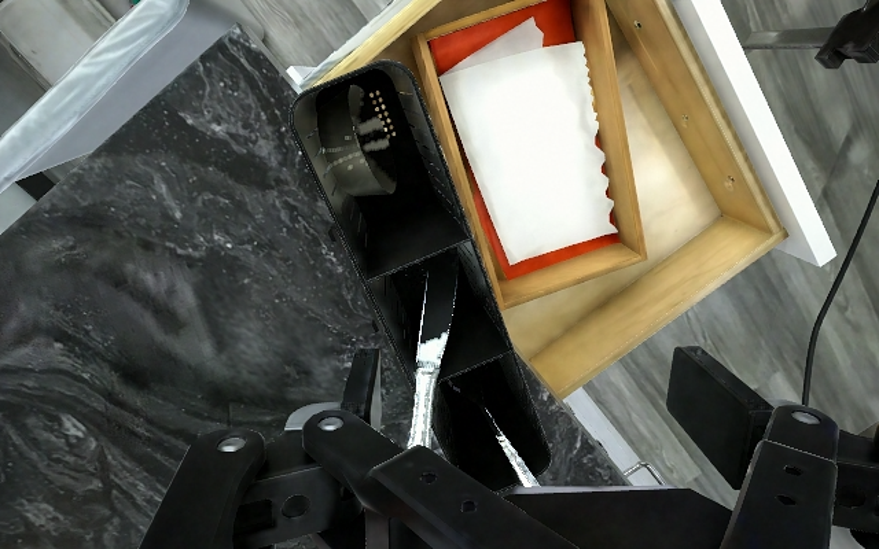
How far ahead of the fingertips, along the approach axis, is the wooden box at (587, 19) (inches)?
13.4
sideways and vertical correction to aim the gripper at the white paper at (532, 158) (inches)? Use signs: + is right and up.
(+3.1, +1.4)
Is the fork at (466, 384) less than 10 inches from where the fingers end?
Yes
What's the left-right, up-down, front-back correction to get the jaws on the short hollow cylinder at (348, 147) (inches)? Use signs: + is right and up and forward.
(-2.7, +2.3, +5.2)
Measure how far the table knife at (445, 283) is from the gripper's fingertips. Answer in inches.
6.3
how far is point (284, 409) away from the gripper tips
Answer in inches.
11.8
